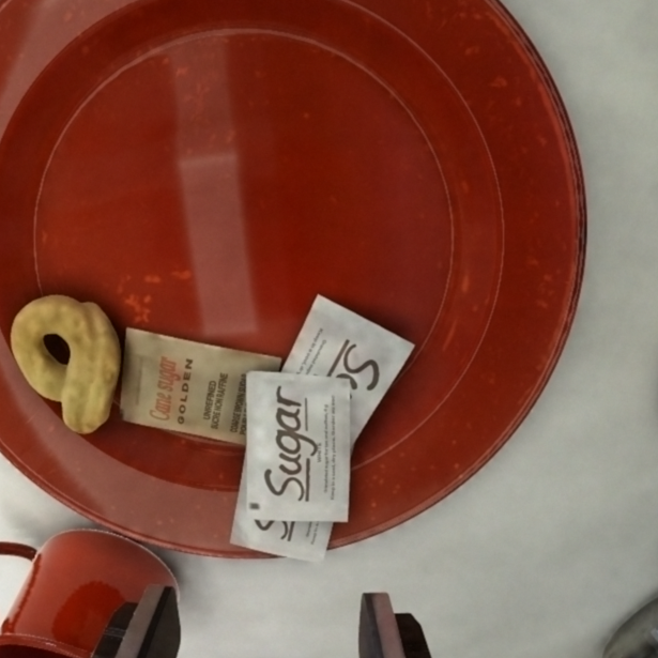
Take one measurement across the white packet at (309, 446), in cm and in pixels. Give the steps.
Physical size ≈ 4.0 cm
Edges: (247, 446), (349, 446)
Size in pixels = 349 − 247 = 102 px
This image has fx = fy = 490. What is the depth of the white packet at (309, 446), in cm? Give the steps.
Depth = focal length × physical size / size in pixels = 490 × 4.0 / 102 = 19.2 cm
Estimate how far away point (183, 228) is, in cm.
17.0
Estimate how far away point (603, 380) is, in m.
0.198
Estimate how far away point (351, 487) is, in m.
0.189
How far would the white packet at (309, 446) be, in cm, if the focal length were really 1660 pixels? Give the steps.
Depth = focal length × physical size / size in pixels = 1660 × 4.0 / 102 = 65.1 cm
